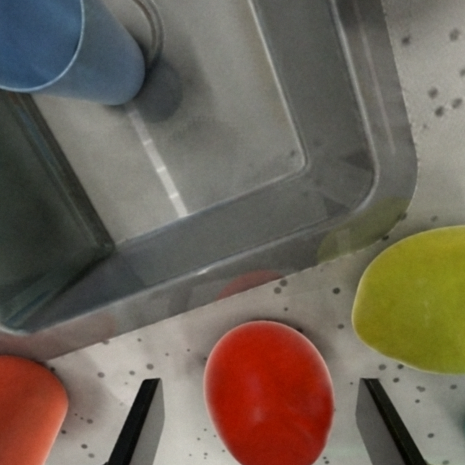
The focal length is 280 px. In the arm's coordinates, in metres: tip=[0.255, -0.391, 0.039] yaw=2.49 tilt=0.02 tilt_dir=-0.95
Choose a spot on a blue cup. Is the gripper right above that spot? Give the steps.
Blue cup: at (12, 27)
Spot straight below the gripper: (259, 362)
Offset right in the picture ≈ -0.100 m
Offset up in the picture ≈ 0.134 m
Picture right, in the arm's axes = (cos(yaw), sin(yaw)) = (cos(2.49), sin(2.49)) = (-0.795, 0.606)
Picture up, in the arm's axes = (-sin(yaw), cos(yaw)) = (-0.606, -0.795)
Move = offset right × picture right + offset up × picture up = -0.100 × (-0.795, 0.606) + 0.134 × (-0.606, -0.795) = (-0.002, -0.167) m
Target = tip + move = (0.255, -0.391) + (-0.002, -0.167) = (0.253, -0.558) m
Distance to move = √((-0.002)² + (-0.167)²) = 0.167 m
Lined up (within 0.02 m)? 0.167 ≥ 0.02, so no
